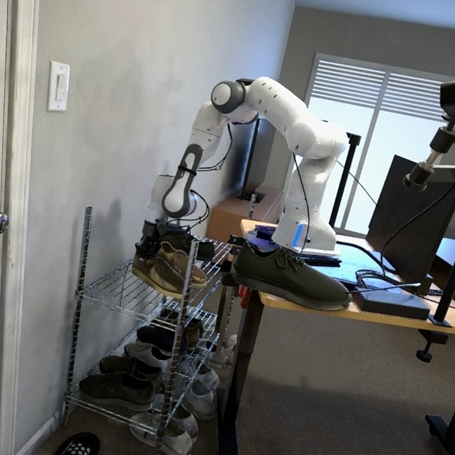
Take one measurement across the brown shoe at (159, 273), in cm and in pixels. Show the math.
True size ≈ 10.8 cm
Edge pixels: (151, 287), (166, 261)
Apparent size = √((166 - 151)² + (287 - 261)²) = 30 px
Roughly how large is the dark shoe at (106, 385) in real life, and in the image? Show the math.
True size ≈ 28.9 cm
Edge pixels: (80, 380), (153, 396)
Apparent size = √((153 - 80)² + (396 - 380)²) = 75 px
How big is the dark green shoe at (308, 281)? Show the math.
True size ≈ 30.5 cm
Edge pixels: (237, 257), (352, 296)
Apparent size = √((352 - 237)² + (296 - 257)²) = 121 px
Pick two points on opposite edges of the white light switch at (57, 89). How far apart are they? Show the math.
True size ≈ 12.1 cm
Edge pixels: (56, 110), (59, 62)
Apparent size = √((59 - 56)² + (110 - 62)²) = 48 px
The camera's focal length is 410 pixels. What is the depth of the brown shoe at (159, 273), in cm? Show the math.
Depth = focal length · true size / apparent size = 410 · 10.8 / 30 = 147.6 cm
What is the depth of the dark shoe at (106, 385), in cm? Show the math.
Depth = focal length · true size / apparent size = 410 · 28.9 / 75 = 158.0 cm
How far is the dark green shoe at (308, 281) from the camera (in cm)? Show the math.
Depth = focal length · true size / apparent size = 410 · 30.5 / 121 = 103.3 cm
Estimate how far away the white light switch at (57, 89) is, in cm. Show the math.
Depth = focal length · true size / apparent size = 410 · 12.1 / 48 = 103.4 cm
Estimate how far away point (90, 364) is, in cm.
175.4
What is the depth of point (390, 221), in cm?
148.9
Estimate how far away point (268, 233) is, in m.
1.429
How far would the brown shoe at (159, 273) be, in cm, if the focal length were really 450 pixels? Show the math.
Depth = focal length · true size / apparent size = 450 · 10.8 / 30 = 162.0 cm
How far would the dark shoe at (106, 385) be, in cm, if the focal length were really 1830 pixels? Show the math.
Depth = focal length · true size / apparent size = 1830 · 28.9 / 75 = 705.2 cm
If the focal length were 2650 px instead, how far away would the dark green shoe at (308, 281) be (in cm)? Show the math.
Depth = focal length · true size / apparent size = 2650 · 30.5 / 121 = 668.0 cm
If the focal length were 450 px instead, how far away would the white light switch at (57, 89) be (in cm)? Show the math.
Depth = focal length · true size / apparent size = 450 · 12.1 / 48 = 113.4 cm
